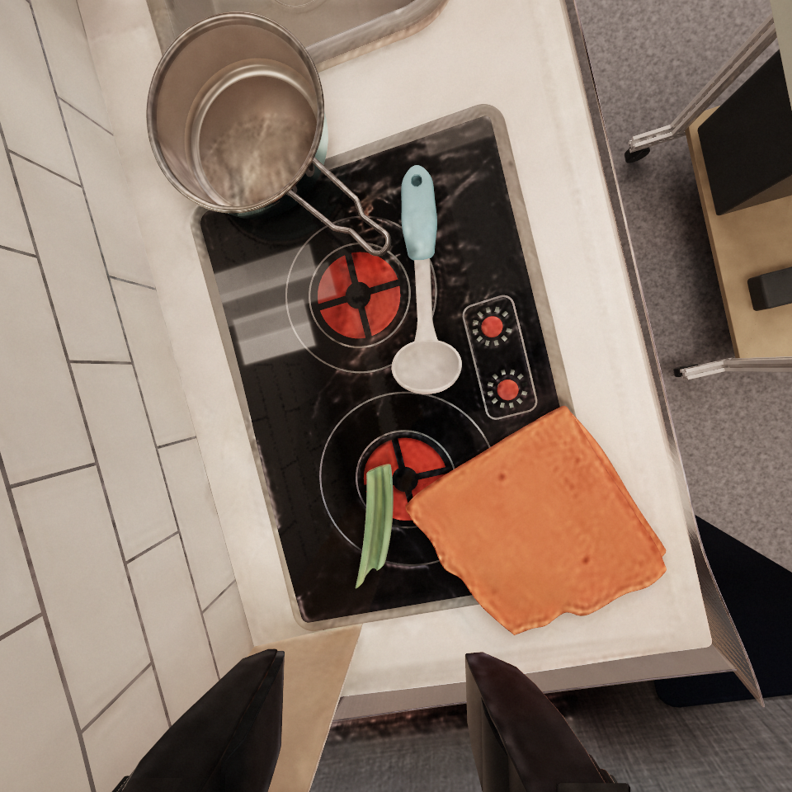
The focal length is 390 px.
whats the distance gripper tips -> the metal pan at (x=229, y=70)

Approx. 31.1 cm

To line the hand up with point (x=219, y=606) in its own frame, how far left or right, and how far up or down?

10.3 cm left / 3.1 cm down

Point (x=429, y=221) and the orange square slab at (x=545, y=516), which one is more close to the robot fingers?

The orange square slab

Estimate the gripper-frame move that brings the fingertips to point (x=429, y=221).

2.4 cm right / 19.1 cm up / 8.7 cm forward

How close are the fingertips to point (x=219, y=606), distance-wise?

Approx. 17.2 cm

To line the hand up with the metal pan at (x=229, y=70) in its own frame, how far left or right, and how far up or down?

9.1 cm left / 28.4 cm up

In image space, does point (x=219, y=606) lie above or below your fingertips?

Above

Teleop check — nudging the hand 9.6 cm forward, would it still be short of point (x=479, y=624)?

Yes

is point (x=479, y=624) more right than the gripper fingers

Yes

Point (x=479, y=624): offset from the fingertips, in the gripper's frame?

5.7 cm right / 4.3 cm down / 13.5 cm forward

